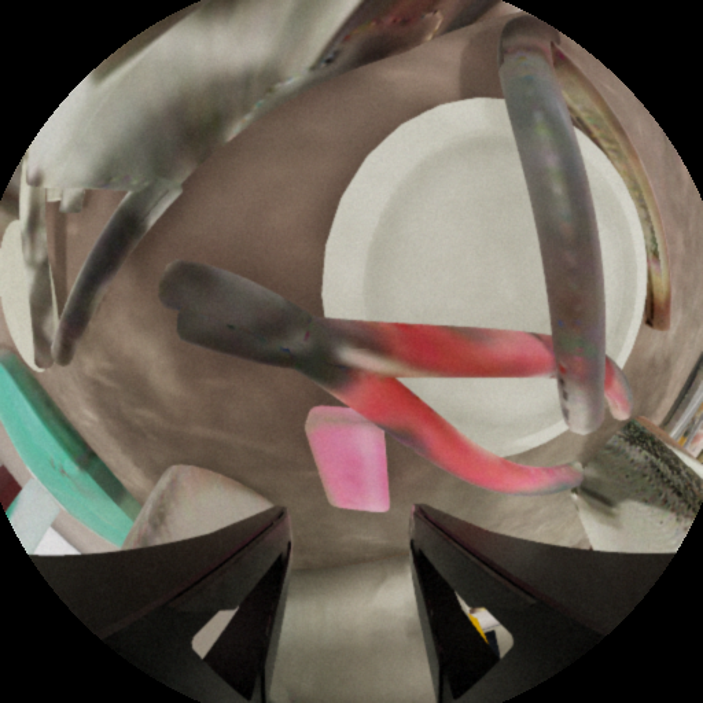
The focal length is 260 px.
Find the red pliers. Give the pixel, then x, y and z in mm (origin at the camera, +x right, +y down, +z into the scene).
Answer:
(364, 386), at (2, 7, 49)

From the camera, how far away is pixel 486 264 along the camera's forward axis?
0.055 metres

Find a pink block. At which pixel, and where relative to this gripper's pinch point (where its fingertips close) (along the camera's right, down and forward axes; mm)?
(339, 444), offset (-3, -30, -2)

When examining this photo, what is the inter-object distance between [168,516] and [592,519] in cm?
20.0

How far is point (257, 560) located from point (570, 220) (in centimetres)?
8.2

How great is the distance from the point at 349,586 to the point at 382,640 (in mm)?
43

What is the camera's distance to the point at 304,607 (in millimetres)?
106

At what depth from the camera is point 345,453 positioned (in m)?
0.068

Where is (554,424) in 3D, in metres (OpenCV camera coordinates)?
(0.069, 0.025, 0.069)

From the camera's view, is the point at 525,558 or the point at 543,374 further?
the point at 543,374

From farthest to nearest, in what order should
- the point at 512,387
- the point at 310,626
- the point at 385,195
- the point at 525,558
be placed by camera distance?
the point at 310,626 > the point at 512,387 > the point at 385,195 > the point at 525,558

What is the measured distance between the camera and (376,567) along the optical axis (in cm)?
11.9

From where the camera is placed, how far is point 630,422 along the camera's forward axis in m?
0.084

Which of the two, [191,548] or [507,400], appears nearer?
[191,548]

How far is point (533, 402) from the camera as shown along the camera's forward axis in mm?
72

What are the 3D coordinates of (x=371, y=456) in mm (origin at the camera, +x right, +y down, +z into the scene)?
(5, 29, 68)

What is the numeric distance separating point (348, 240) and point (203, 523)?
0.332 feet

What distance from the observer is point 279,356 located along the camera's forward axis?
0.046 metres

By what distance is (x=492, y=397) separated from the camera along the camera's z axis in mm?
70
